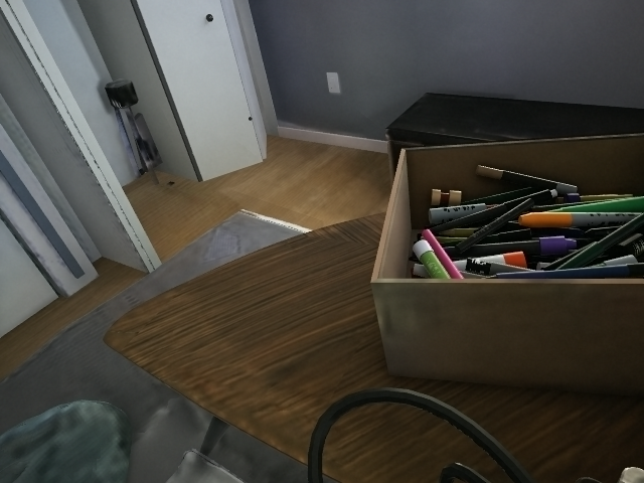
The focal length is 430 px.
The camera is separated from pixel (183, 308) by 446 millimetres.
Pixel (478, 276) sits 348 millimetres from the camera.
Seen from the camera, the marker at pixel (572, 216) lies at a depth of 362 millimetres.
